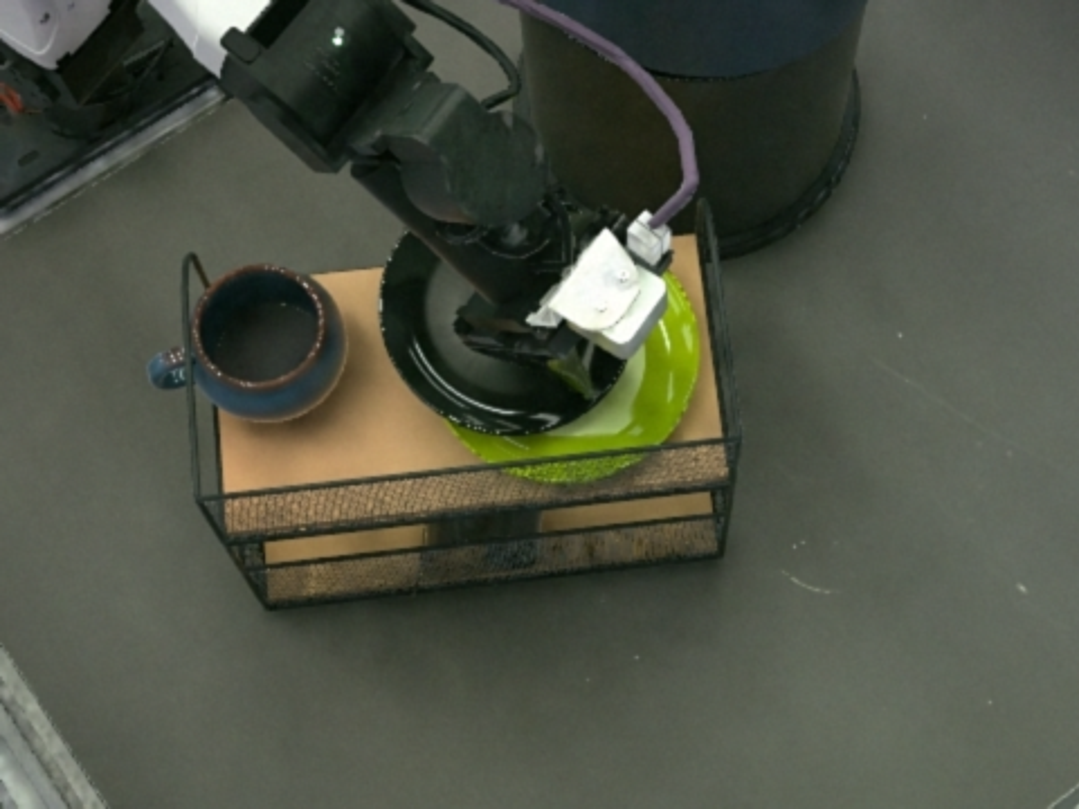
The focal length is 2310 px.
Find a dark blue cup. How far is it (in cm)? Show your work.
Position in the image: (297, 335)
Opposite edges: (264, 263), (274, 422)
Size in pixels = sqrt((274 - 264)**2 + (422 - 263)**2) = 159 px
True size ~ 8.9 cm
Distance = focal length * true size / size in pixels = 2310 * 8.9 / 159 = 129.3 cm
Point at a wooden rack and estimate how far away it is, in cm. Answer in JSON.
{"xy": [360, 497], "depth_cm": 126.3}
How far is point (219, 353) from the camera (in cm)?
133.0
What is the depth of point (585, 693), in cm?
145.8
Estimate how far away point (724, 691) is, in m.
1.461
